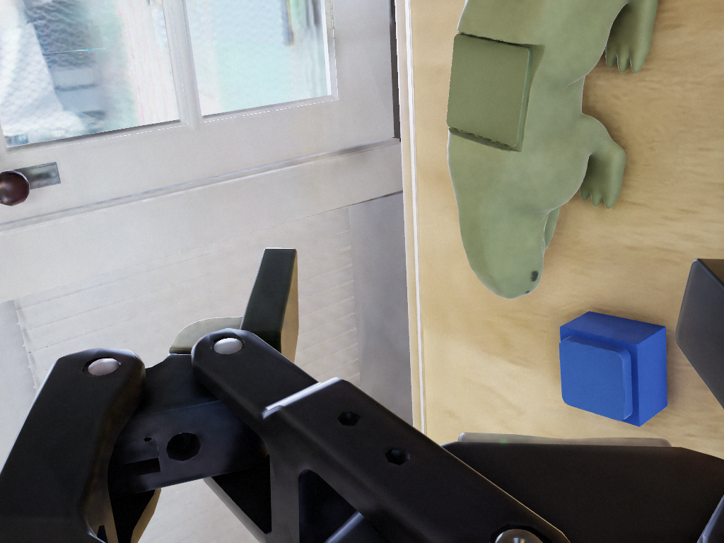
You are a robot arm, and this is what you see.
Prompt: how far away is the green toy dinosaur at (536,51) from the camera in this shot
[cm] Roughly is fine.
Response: 21

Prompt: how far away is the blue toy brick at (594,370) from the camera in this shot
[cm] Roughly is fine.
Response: 26

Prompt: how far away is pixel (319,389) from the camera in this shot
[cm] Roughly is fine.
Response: 10

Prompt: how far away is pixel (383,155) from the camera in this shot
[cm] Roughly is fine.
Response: 163

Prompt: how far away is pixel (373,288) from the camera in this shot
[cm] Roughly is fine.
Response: 171

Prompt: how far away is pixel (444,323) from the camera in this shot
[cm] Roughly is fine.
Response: 35

